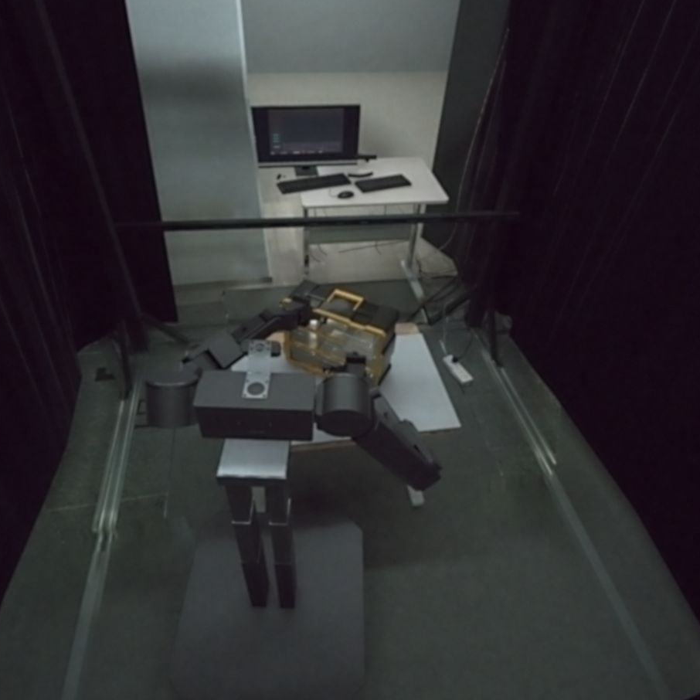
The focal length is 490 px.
<question>Could you estimate how far the screen at pixel (x=283, y=127) is from the camera? Measure in m. Tell me briefly.</question>
<answer>Close to 2.76m.</answer>
<question>Measured from the camera, is the keyboard at pixel (x=402, y=181) farther than pixel (x=688, y=283)?</question>
<answer>yes</answer>
<question>Check: pixel (x=29, y=338) nearer than 1m to camera?</question>
<answer>no</answer>
<question>Tell me the distance from the viewpoint to pixel (x=285, y=627). Measure in m. Tell me briefly.</question>
<answer>Depth: 1.58m.</answer>
<question>please estimate depth for pixel (x=1, y=177)
Measure in m. Tell me briefly.</question>
<answer>Around 1.65m.</answer>
<question>Determine whether pixel (x=84, y=69) or pixel (x=149, y=164) is closer to the camera. Answer in a sentence.</question>
<answer>That would be pixel (x=84, y=69).</answer>
<question>Give the depth of pixel (x=41, y=290) relative to the camera. Measure in m. Answer in a sentence.</question>
<answer>I'd estimate 2.00m.</answer>
<question>How far would I have to move to get from the screen at pixel (x=283, y=127) to pixel (x=84, y=69) in a straight line? Measure in m. Tell me briefly.</question>
<answer>Straight line: 1.09m.</answer>
